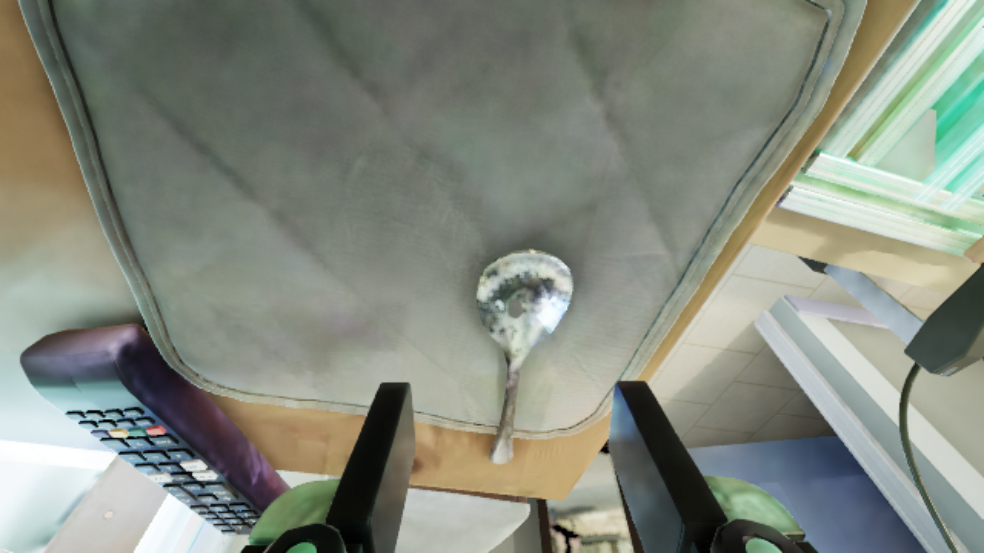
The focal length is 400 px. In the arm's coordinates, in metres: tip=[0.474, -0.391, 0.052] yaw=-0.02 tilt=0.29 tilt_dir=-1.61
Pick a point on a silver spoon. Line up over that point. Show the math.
Silver spoon: at (503, 280)
Going straight down, the gripper lands at: (507, 278)
Gap right in the image ≈ -0.001 m
Gap up in the image ≈ -0.001 m
Image right, in the arm's axes = (cos(yaw), sin(yaw)) = (cos(-0.02), sin(-0.02)) = (1.000, -0.020)
Image up, in the arm's axes = (-sin(yaw), cos(yaw)) = (0.020, 1.000)
Move = gap right · image right + gap up · image up = -0.001 · (1.000, -0.020) + (-0.001) · (0.020, 1.000) = (-0.001, -0.001) m
Target = tip + move = (0.474, -0.391) + (-0.001, -0.001) = (0.473, -0.392) m
Distance to move = √((-0.001)² + (-0.001)²) = 0.001 m
Lined up already (within 0.02 m)? 0.001 < 0.02, so yes
